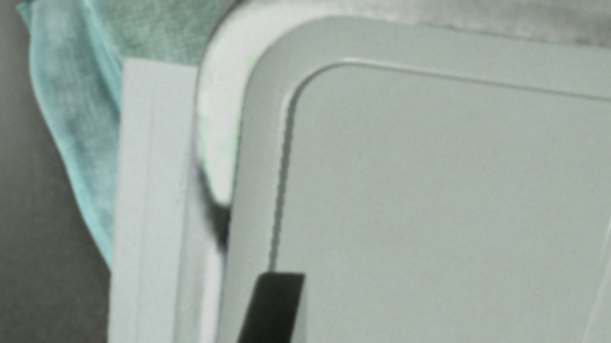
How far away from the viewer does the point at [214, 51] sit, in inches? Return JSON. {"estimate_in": 8.3}
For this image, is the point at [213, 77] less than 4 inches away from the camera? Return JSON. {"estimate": false}
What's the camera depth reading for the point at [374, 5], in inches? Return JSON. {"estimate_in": 8.1}
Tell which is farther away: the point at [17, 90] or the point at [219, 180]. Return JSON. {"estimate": "point at [17, 90]"}
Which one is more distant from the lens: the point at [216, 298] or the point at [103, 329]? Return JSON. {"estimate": "point at [103, 329]"}
